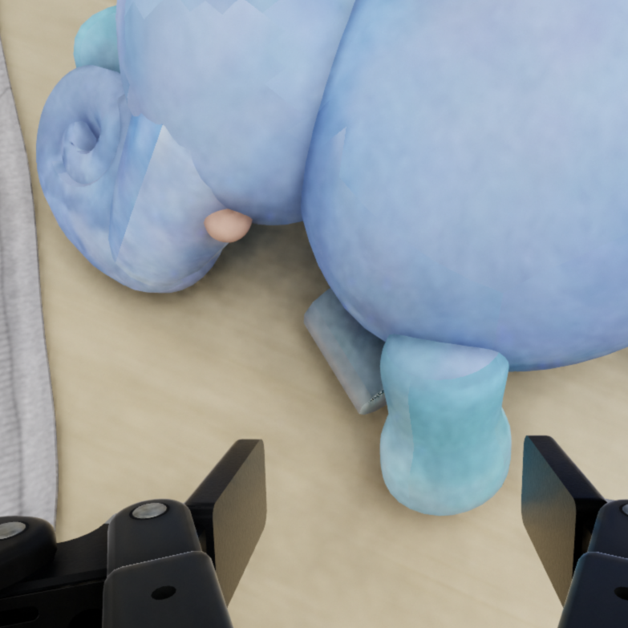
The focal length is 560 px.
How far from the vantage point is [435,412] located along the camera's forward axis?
0.142m

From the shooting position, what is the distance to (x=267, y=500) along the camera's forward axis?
0.201 metres

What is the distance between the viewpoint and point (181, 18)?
0.438ft

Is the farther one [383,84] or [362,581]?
[362,581]

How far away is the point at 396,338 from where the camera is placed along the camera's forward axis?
0.148m

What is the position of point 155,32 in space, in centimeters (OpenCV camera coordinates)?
(-3.5, -6.3, 13.8)

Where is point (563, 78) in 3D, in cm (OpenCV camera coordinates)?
(5.0, -4.7, 10.8)

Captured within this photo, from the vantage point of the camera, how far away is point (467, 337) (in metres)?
0.137

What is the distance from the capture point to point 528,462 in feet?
0.391

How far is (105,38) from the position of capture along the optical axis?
210mm

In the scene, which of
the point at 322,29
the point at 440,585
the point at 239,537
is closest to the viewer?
the point at 239,537

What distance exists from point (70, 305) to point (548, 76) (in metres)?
0.199

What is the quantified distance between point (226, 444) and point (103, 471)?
4.6cm

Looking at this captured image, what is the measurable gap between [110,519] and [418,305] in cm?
7.9

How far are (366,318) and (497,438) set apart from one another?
53 millimetres

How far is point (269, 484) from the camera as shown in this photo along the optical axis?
0.203 meters

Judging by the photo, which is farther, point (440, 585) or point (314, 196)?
point (440, 585)

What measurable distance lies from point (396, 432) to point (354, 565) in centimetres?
6.1

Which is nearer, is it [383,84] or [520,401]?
[383,84]

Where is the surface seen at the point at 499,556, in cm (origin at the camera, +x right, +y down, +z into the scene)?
(6.4, 8.4, 18.1)

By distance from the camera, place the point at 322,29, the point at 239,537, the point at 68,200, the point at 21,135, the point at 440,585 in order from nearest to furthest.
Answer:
the point at 239,537, the point at 322,29, the point at 440,585, the point at 68,200, the point at 21,135

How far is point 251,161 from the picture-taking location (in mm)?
146

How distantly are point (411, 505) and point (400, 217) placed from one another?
0.092 metres
